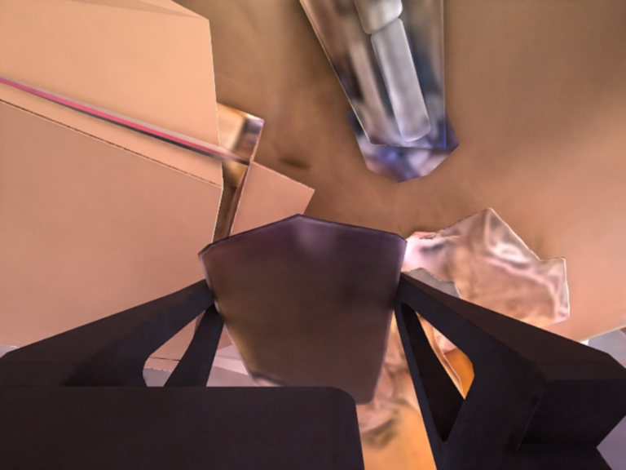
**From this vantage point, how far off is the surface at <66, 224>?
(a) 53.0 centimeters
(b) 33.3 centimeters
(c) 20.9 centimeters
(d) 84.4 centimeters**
c

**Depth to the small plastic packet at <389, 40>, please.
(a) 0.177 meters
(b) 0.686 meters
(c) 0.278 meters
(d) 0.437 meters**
a

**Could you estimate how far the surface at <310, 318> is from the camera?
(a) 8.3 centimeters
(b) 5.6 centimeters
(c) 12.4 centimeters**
c

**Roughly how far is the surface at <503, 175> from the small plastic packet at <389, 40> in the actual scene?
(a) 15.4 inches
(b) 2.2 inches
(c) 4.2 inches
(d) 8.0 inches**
d

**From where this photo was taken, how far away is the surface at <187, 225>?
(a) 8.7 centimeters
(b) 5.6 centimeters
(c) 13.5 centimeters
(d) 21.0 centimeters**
d

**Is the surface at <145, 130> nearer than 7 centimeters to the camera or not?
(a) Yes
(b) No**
b

